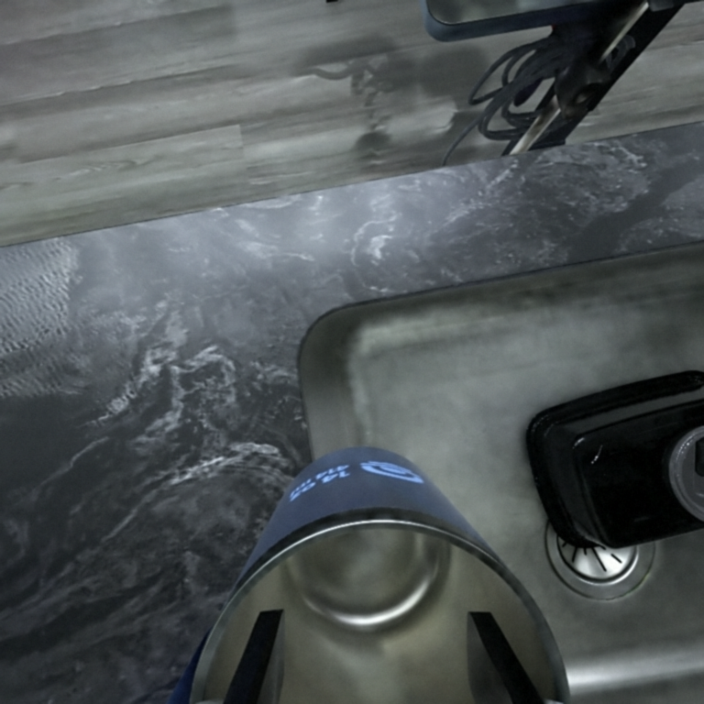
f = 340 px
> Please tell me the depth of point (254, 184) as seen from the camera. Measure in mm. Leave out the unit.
1157
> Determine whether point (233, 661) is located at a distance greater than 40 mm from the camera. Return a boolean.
true
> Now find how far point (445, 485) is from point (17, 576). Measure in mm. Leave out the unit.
352
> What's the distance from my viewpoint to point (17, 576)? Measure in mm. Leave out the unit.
223
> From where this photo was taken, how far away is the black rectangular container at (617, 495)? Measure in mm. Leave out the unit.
313
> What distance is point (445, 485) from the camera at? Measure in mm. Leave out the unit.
363
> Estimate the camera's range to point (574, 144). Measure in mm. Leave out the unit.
240
